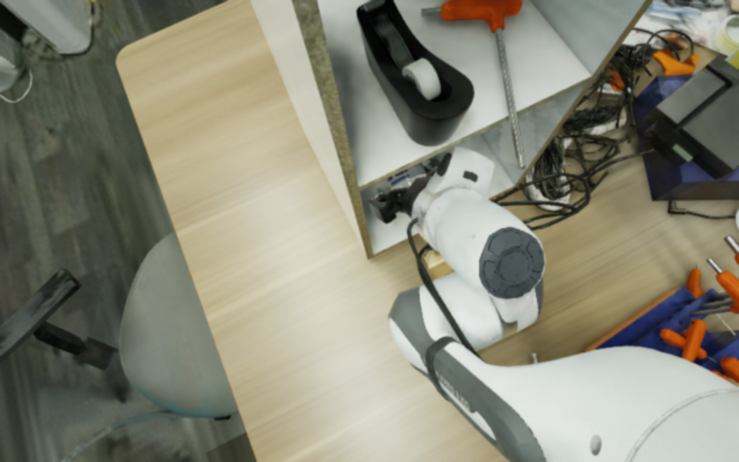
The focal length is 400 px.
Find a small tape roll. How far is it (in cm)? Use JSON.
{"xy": [430, 89], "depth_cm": 38.2}
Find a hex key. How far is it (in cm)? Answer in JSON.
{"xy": [496, 8], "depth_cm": 44.8}
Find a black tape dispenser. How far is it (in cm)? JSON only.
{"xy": [428, 121], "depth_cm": 36.5}
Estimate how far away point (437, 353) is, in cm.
37.8
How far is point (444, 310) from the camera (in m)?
0.428
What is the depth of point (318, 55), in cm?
22.8
